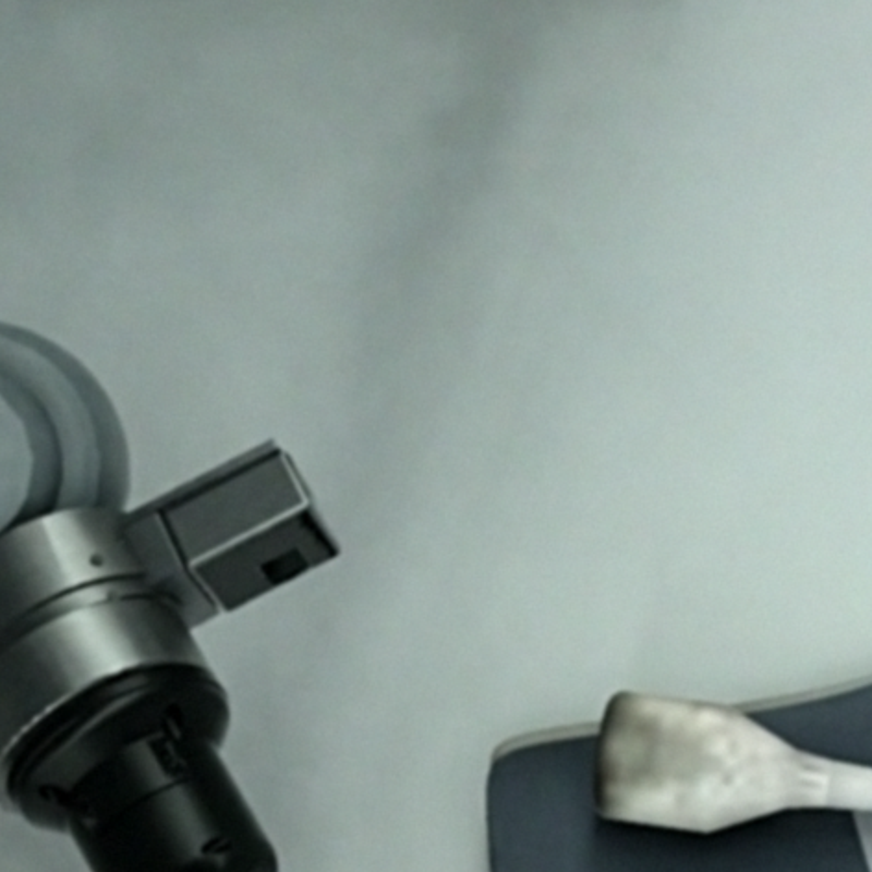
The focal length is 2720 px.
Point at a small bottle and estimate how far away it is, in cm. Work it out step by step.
Position in the image: (699, 769)
Edges: (596, 751), (827, 784)
Size in the image = √((827 - 596)² + (784 - 751)²) = 233 px
Real size ≈ 7.7 cm
Distance from the camera = focal length × real size / size in the image = 2720 × 7.7 / 233 = 89.9 cm
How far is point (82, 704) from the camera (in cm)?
77.4
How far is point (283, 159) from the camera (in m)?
1.168
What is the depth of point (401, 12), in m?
1.211
